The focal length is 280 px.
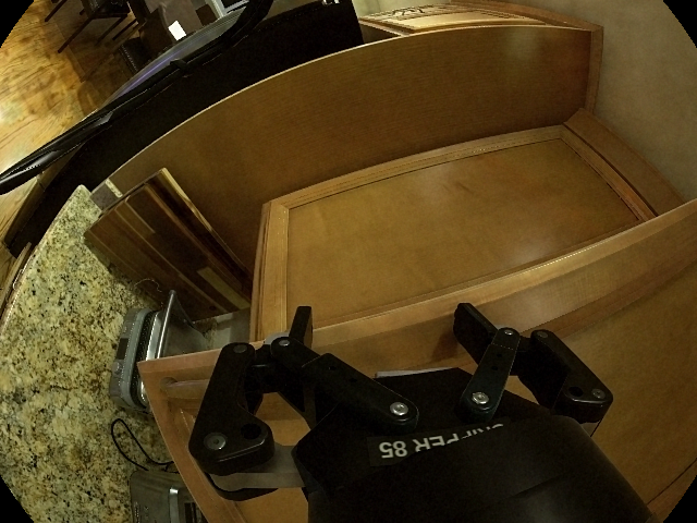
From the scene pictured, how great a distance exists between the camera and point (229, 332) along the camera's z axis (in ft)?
2.95

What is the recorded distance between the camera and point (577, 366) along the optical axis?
82mm

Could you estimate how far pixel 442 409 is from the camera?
75mm

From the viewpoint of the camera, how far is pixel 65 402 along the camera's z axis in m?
0.35

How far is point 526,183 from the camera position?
503 millimetres

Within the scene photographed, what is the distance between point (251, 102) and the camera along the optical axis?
1.712 feet

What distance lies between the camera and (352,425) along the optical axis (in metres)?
0.07

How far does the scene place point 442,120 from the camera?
1.996 feet

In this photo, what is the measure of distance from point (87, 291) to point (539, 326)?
0.90m

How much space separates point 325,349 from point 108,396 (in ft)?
2.43

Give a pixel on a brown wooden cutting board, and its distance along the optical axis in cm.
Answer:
[142, 243], 58.3 cm

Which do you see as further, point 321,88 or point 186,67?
point 321,88

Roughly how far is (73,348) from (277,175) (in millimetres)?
699

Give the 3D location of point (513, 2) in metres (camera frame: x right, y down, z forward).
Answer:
(0.615, -0.964, 0.598)

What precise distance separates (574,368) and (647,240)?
7.01 inches

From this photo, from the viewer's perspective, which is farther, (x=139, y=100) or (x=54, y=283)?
(x=54, y=283)

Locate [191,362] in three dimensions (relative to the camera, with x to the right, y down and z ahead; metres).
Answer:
(-0.131, 0.084, 0.199)

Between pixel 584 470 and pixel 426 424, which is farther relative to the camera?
pixel 426 424
